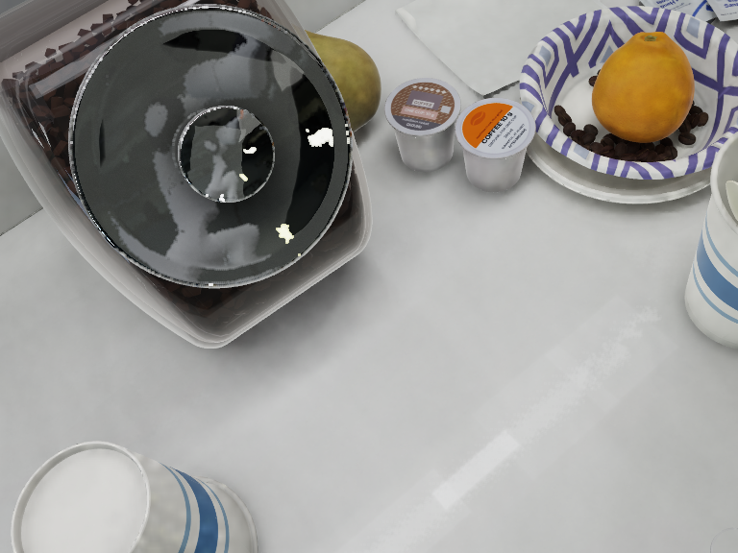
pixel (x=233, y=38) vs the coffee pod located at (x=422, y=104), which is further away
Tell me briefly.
The coffee pod located at (x=422, y=104), I'd say.

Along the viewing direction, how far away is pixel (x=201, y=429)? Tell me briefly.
About 433mm from the camera.

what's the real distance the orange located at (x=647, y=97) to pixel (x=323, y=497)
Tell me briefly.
Straight line: 307mm.

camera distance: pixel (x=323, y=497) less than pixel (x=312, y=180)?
No

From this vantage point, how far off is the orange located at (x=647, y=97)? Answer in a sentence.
The orange located at (x=647, y=97) sits about 448mm away.

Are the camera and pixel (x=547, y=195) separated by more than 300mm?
Yes

